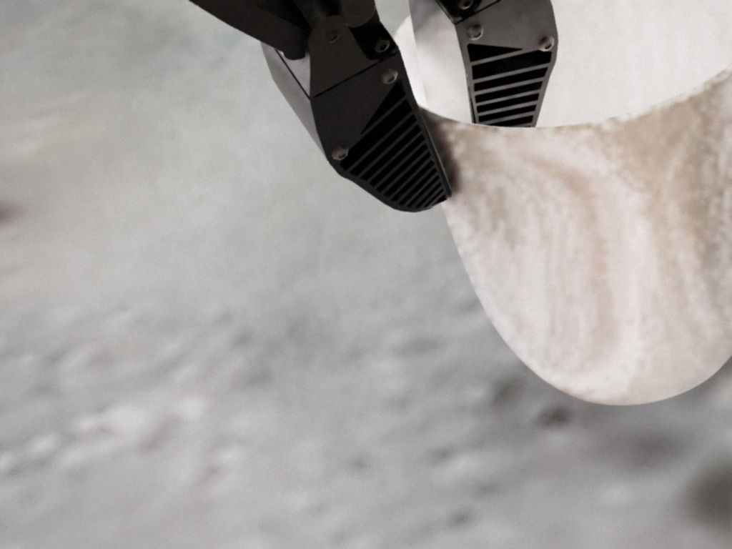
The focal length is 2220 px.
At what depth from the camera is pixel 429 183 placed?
0.509 m

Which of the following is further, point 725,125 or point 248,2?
point 725,125

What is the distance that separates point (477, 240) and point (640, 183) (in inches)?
1.82

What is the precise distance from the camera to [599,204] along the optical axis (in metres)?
0.499

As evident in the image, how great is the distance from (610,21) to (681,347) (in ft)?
0.292

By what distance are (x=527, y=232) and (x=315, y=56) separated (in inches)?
3.07

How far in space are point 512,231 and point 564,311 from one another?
0.081 ft

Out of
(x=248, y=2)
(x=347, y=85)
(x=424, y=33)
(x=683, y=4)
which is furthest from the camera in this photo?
(x=683, y=4)

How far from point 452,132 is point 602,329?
0.206ft

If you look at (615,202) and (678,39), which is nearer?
(615,202)

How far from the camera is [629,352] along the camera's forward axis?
0.528m

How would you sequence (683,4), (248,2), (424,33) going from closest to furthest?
(248,2)
(424,33)
(683,4)

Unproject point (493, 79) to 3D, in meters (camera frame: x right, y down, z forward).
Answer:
(0.028, -0.043, 0.495)

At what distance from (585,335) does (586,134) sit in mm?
61

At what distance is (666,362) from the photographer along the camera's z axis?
533 millimetres

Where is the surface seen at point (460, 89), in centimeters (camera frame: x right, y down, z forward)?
(2.1, -4.1, 49.5)

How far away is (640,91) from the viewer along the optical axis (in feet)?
1.876

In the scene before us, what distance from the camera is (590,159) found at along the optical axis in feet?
1.609

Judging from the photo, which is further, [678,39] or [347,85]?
[678,39]

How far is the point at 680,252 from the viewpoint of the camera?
511 millimetres

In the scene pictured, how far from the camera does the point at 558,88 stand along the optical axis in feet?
1.880

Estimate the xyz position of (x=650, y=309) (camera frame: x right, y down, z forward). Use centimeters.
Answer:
(6.6, 0.8, 51.9)

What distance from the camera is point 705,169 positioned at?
502mm
